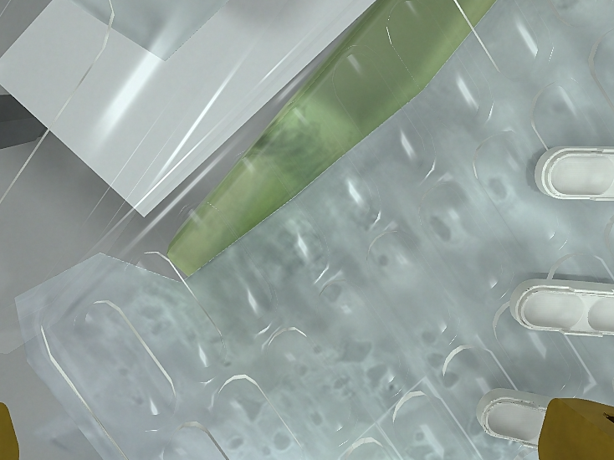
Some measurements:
distance camera the white insert seen at x=507, y=415
1: 18 cm
2: 27 cm

2

From the camera's point of view, is the white shell seen at x=596, y=287 more than 60 cm away?
1: No
2: Yes

1

How far apart, point to point, are the white insert seen at x=507, y=415 and the white shell seen at x=596, y=287?
1: 3 cm
2: 8 cm
3: 2 cm
4: 5 cm

2

Give me the range from the camera to the point at x=597, y=186.
1: 6 cm
2: 3 cm
3: 12 cm
4: 24 cm

4

Say the depth of the point at x=488, y=428.
1: 26 cm
2: 41 cm

1

Give me the range from the camera to the point at x=583, y=177.
1: 9 cm
2: 24 cm
3: 15 cm

2

